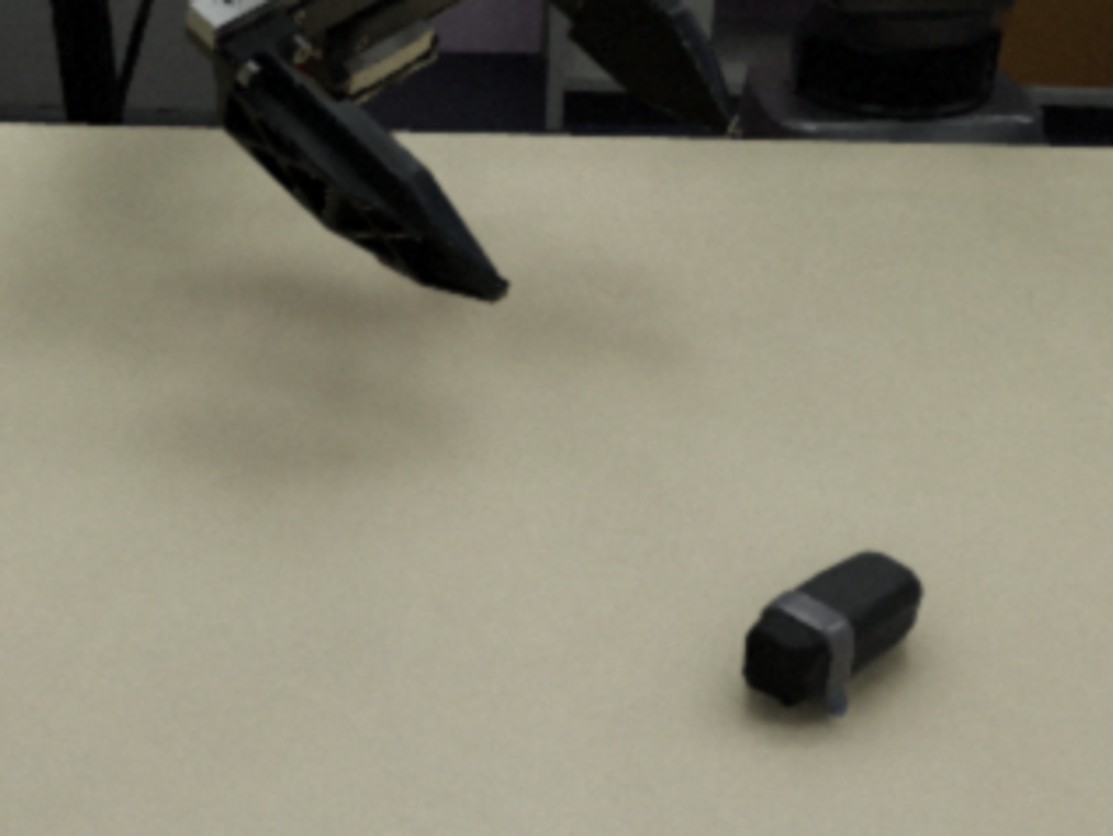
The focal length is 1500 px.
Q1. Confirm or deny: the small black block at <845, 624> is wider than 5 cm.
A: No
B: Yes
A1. A

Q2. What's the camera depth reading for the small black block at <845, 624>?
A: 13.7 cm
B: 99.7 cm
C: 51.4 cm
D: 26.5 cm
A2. D

